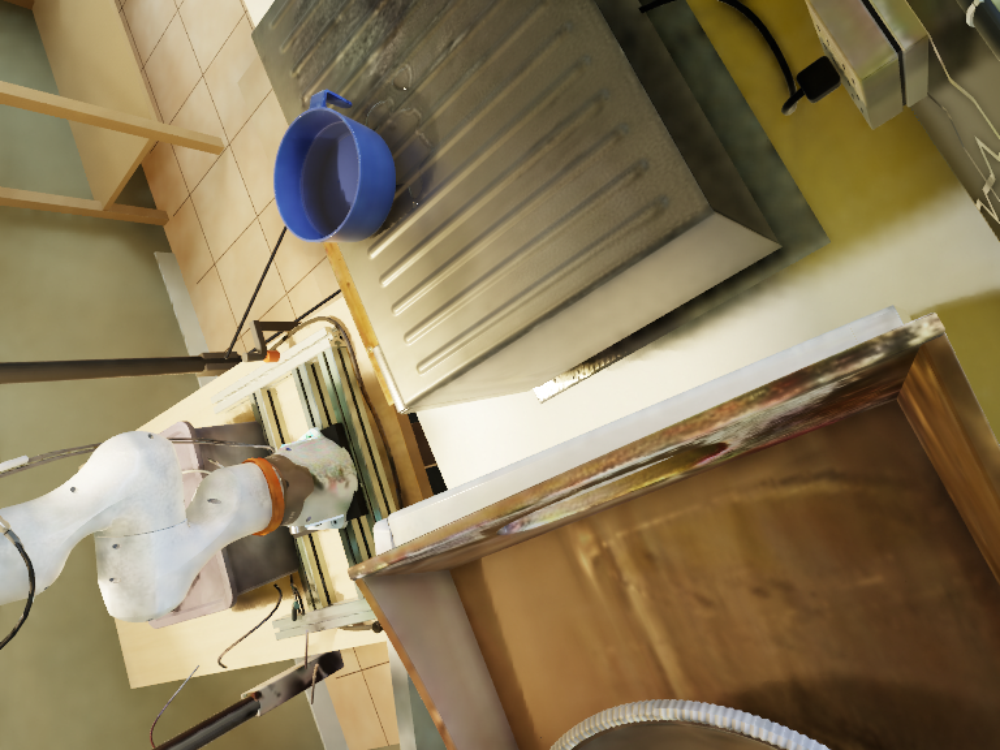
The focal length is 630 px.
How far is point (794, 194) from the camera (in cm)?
58.7
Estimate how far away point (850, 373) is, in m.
0.25
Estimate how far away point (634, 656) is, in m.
0.37
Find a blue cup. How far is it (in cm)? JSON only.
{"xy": [327, 156], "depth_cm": 53.9}
